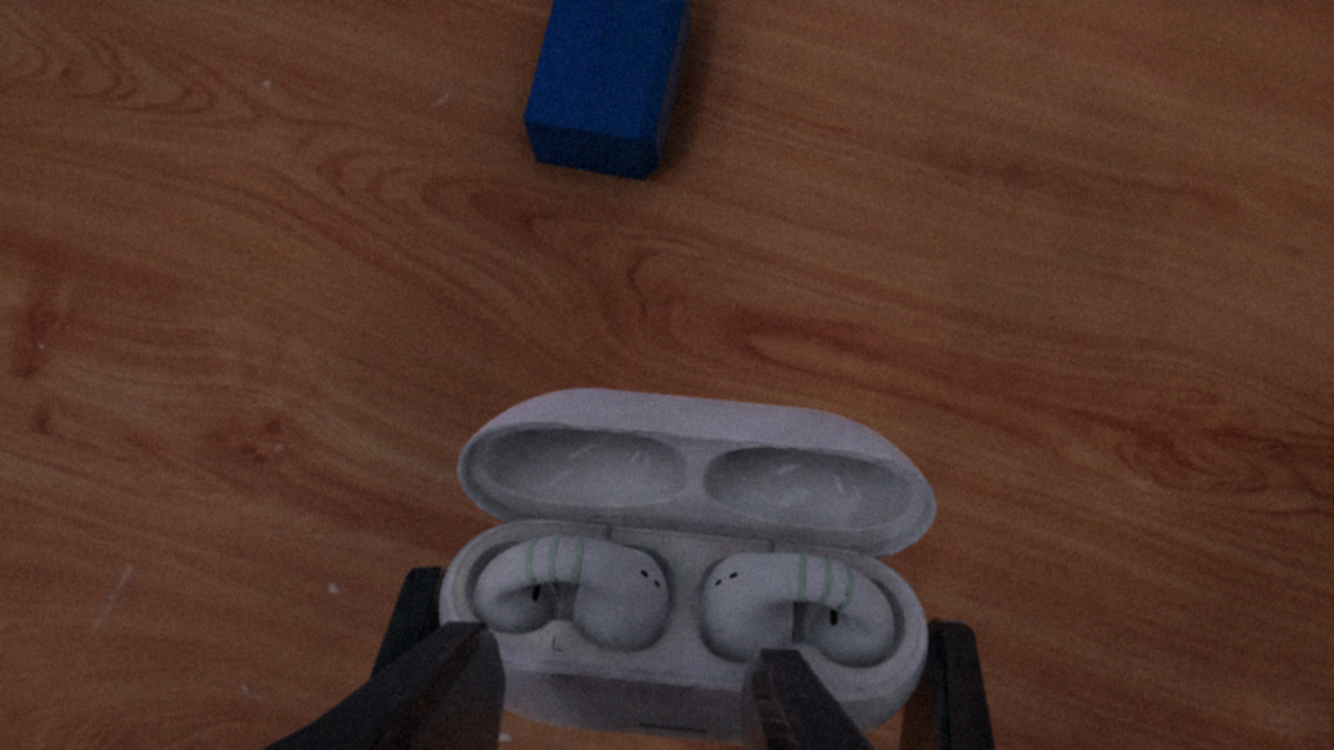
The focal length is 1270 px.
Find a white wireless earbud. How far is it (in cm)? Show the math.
Location: (504, 591)
Opposite edges: (480, 574), (668, 604)
Apparent span = sqrt((668 - 480)**2 + (604 - 574)**2) = 190 px
True span ~ 2.6 cm
Depth = focal length * true span / apparent span = 1270 * 2.6 / 190 = 17.4 cm
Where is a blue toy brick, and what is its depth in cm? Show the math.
Location: (607, 43)
Opposite edges: (536, 64), (675, 95)
Apparent span = sqrt((675 - 536)**2 + (95 - 64)**2) = 142 px
True span ~ 4.9 cm
Depth = focal length * true span / apparent span = 1270 * 4.9 / 142 = 43.8 cm
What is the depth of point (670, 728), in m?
0.178
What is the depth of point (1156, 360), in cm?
41.4
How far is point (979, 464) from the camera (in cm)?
40.7
